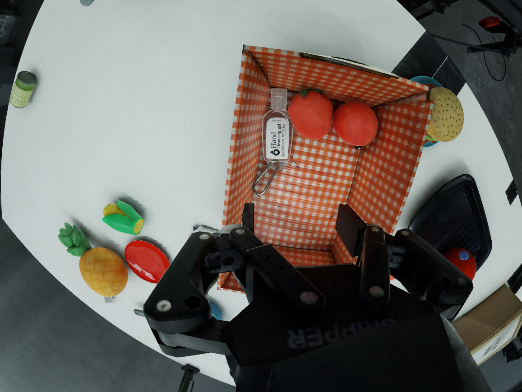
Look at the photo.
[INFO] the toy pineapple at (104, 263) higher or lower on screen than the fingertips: lower
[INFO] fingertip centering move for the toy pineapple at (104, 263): left: 294 mm, then down: 165 mm
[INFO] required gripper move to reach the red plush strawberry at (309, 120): right: 27 mm, then up: 62 mm, then forward: 87 mm
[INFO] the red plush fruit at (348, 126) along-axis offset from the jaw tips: 74 mm
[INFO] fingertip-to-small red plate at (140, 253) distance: 335 mm
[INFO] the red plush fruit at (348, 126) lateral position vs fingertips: right: 66 mm
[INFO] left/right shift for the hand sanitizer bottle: left: 2 mm
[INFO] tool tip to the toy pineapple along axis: 125 mm
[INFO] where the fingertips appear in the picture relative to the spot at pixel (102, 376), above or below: above
